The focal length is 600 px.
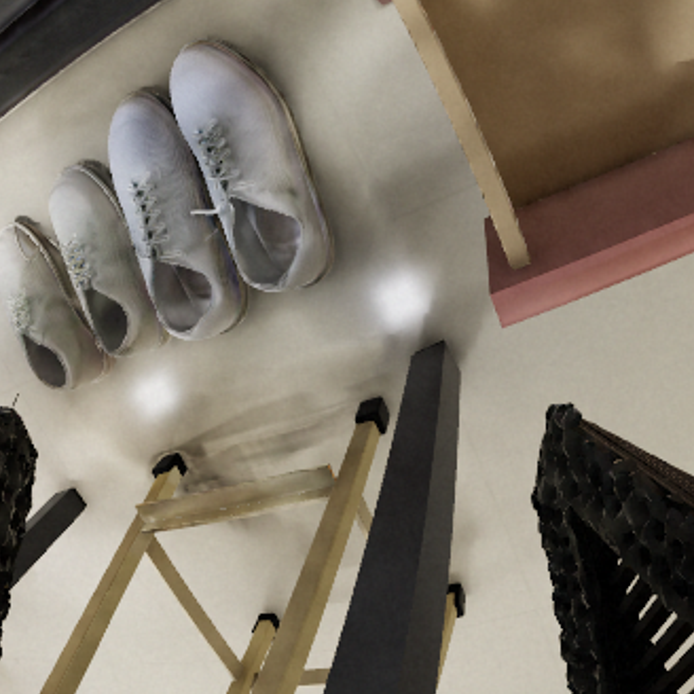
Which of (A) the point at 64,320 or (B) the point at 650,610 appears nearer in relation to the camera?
(B) the point at 650,610

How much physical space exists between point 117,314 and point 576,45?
582 mm

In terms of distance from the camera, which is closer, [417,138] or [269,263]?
[417,138]

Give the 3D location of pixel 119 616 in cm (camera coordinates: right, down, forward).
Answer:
(-40.5, 50.7, 98.7)

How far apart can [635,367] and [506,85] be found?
1.377ft

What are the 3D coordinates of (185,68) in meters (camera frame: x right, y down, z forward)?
(-0.164, -0.285, 0.558)

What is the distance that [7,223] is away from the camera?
0.722 m

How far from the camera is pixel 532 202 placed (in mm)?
380

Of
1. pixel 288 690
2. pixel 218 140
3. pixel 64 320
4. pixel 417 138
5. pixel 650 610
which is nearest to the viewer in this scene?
pixel 650 610

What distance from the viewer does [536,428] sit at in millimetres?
697

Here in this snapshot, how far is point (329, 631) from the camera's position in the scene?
0.891 m

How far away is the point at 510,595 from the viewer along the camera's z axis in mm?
802

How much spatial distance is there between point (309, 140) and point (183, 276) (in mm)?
218

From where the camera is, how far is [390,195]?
24.61 inches

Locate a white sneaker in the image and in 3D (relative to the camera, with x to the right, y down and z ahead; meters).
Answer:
(263, 166), at (-0.080, -0.175, 0.563)

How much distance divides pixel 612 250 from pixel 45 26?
0.684 meters

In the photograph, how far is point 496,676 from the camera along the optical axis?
87.4 cm

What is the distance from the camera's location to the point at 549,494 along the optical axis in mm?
99
